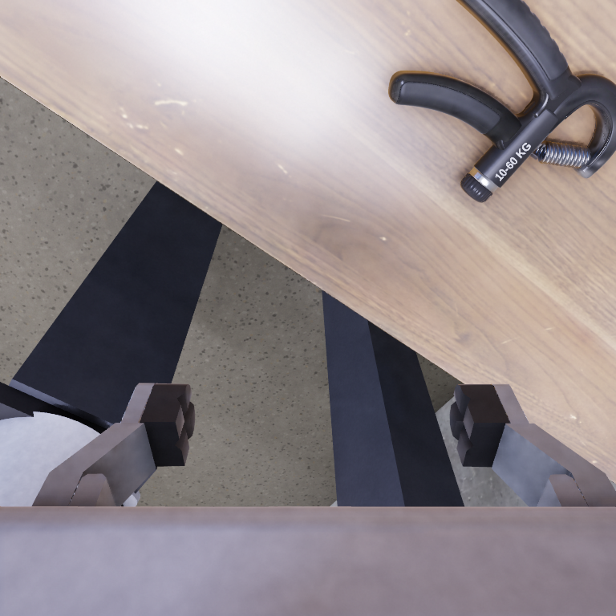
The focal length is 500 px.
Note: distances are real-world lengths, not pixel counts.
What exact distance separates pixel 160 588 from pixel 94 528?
0.019 meters

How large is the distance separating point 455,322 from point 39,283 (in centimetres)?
130.8

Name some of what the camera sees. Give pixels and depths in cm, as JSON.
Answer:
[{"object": "black grip strengthener", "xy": [504, 135], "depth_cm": 31.6}]

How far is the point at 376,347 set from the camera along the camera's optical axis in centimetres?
98.6

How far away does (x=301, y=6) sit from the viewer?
29.4cm

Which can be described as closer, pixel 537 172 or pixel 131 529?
pixel 131 529

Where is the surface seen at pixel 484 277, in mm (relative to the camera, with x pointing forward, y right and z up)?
(396, 141, 24)

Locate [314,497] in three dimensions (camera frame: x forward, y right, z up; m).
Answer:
(1.923, 0.026, -0.734)

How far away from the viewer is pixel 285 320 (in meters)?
1.468

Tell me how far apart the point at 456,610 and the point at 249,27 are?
314 millimetres

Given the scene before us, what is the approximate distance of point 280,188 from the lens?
1.160 ft

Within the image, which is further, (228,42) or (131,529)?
(228,42)

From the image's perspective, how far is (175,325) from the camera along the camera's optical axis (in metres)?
0.646

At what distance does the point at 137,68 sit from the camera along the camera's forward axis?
1.019 ft

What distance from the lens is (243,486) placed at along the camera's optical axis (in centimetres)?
188.0

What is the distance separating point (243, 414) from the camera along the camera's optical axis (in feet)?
5.493

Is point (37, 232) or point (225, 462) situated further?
point (225, 462)
